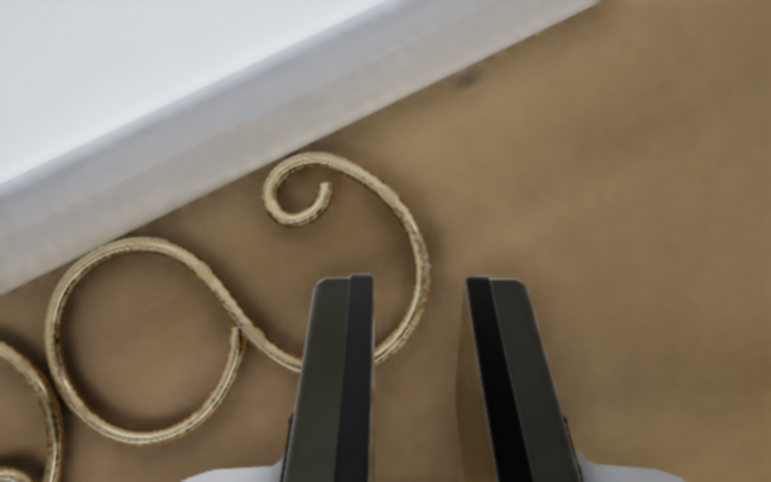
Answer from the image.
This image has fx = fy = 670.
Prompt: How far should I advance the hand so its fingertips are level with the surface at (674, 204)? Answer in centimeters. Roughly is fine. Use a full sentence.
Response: The forward offset of the surface at (674, 204) from the gripper's fingertips along the gripper's pointing direction is 4 cm.

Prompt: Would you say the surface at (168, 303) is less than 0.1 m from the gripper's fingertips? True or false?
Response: True.

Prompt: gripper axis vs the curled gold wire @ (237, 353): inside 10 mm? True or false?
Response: False.

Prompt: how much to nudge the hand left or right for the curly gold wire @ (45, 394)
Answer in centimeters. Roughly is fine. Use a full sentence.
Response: The lateral shift required before the jaws line up with the curly gold wire @ (45, 394) is 6 cm left.

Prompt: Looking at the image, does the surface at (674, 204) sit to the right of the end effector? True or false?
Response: True.

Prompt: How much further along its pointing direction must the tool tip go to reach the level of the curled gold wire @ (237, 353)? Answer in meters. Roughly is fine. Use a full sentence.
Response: Counting only the direction the gripper points, the curled gold wire @ (237, 353) is ahead of the jaw tips by 0.02 m.

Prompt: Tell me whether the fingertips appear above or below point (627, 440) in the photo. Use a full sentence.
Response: In the photo, the fingertips are above point (627, 440).

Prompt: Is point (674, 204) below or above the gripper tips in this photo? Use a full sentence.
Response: Point (674, 204) appears above the gripper tips in the photo.

